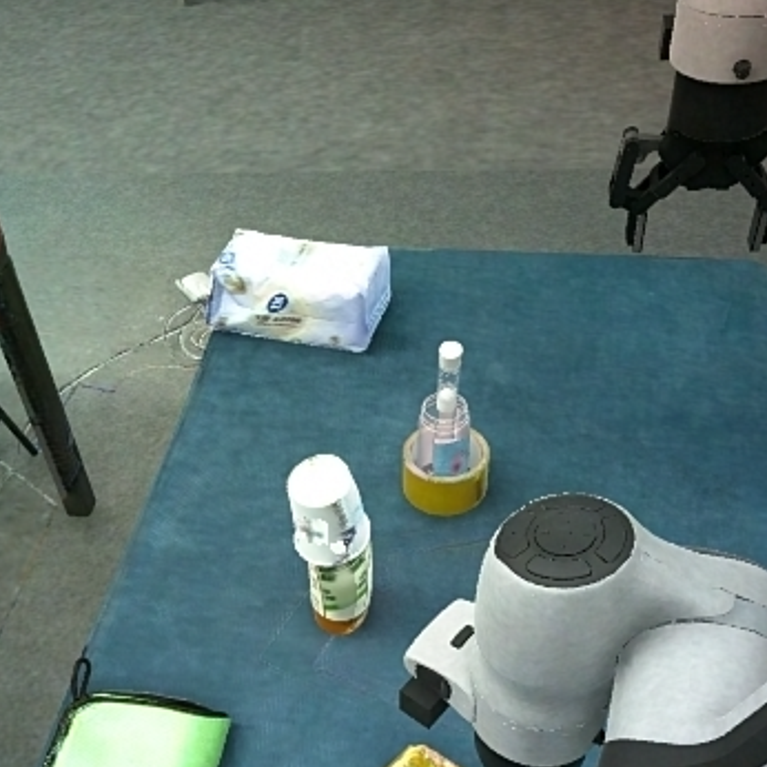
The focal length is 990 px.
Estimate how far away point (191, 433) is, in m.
1.215
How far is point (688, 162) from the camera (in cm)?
77.3
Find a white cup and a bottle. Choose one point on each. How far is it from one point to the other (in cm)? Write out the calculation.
White cup: at (329, 522), depth ≈ 85.8 cm
Bottle: at (338, 590), depth ≈ 93.5 cm
Offset across the image ≈ 6.6 cm
Depth offset = 93.5 - 85.8 = 7.7 cm
Total distance = √(offset across the image² + depth offset²) = √(6.6² + 7.7²) = 10.1 cm
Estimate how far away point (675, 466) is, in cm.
108.1
